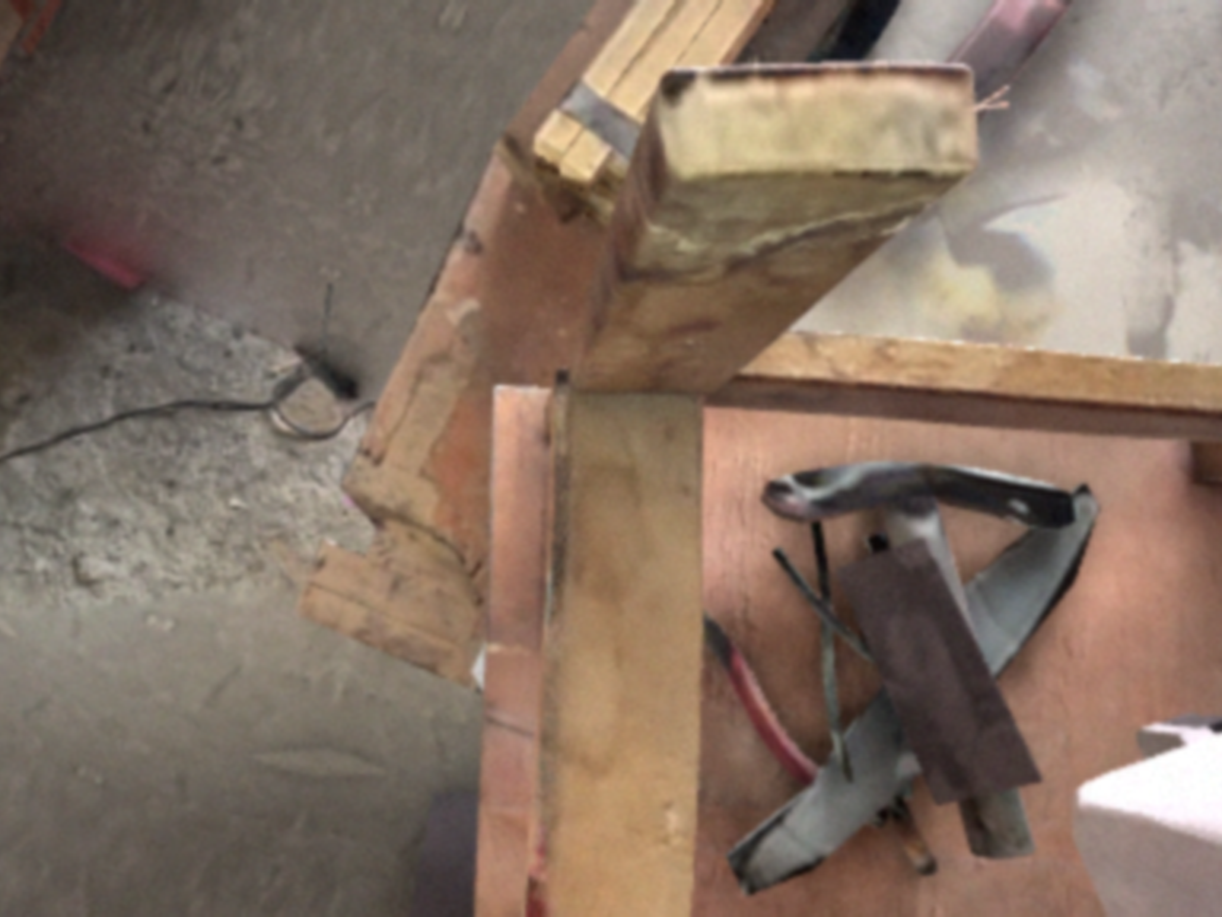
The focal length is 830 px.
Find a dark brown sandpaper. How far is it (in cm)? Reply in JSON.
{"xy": [978, 721], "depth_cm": 31.4}
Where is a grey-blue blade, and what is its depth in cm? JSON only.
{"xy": [886, 762], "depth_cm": 33.9}
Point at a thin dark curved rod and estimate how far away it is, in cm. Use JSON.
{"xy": [832, 702], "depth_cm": 33.8}
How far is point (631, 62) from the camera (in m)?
0.368
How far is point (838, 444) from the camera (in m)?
0.373
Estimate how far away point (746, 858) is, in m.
0.326
